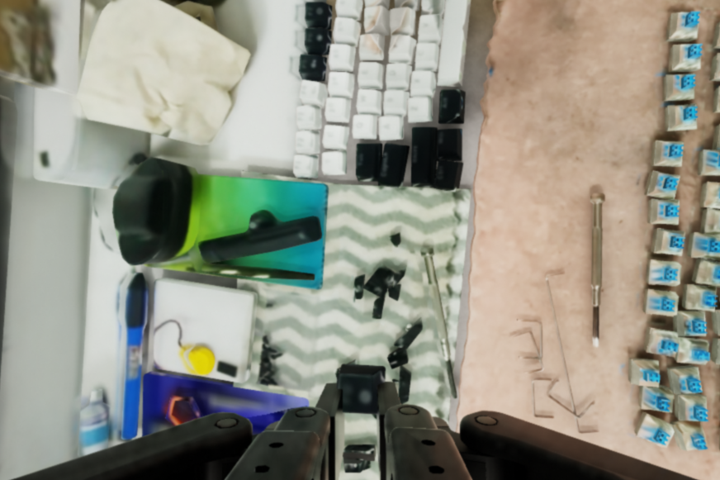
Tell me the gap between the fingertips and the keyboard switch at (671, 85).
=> About 24.5cm
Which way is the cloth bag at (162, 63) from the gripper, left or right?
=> Left
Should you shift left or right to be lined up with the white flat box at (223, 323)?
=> Left
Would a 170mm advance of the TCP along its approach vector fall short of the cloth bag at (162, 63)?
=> Nope
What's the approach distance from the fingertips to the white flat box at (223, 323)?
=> About 12.7cm
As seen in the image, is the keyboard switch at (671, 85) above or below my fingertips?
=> Above
